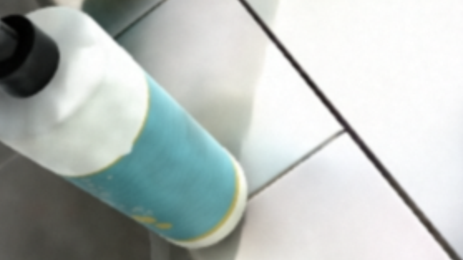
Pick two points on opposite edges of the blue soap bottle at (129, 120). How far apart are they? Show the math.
Physical span ≈ 5.7 cm
Opposite edges: (78, 186), (158, 84)
Apparent span = √((158 - 78)² + (186 - 84)²) = 130 px
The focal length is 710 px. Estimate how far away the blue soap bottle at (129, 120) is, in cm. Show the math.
Distance = focal length · physical span / apparent span = 710 · 5.7 / 130 = 31.1 cm
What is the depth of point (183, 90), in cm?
45.4
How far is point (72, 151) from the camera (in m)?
0.28
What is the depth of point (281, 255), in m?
0.38
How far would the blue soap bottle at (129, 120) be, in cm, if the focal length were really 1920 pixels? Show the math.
Distance = focal length · physical span / apparent span = 1920 · 5.7 / 130 = 84.2 cm
